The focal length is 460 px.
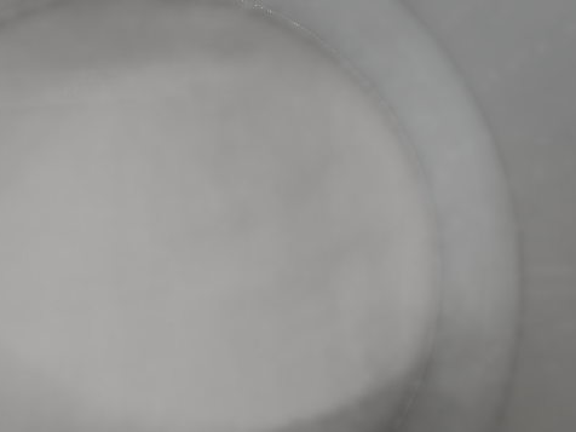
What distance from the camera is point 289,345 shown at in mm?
77

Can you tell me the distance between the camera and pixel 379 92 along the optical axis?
0.09 metres

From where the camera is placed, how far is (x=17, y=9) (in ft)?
0.25

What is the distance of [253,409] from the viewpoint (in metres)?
0.07

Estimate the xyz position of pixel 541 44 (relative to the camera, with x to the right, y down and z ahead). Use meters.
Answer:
(0.036, -0.024, 0.061)

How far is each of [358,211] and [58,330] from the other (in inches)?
2.05

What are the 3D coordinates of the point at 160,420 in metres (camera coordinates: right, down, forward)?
(-0.019, 0.031, 0.071)

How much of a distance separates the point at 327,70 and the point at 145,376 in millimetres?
62

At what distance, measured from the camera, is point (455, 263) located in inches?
3.27

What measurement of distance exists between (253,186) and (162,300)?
24 mm

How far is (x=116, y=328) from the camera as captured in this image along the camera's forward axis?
0.07 meters

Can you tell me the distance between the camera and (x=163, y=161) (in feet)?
0.25

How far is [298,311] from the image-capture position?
0.08m

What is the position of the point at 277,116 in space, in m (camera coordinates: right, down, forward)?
(-0.001, -0.018, 0.083)

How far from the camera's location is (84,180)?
0.243 feet
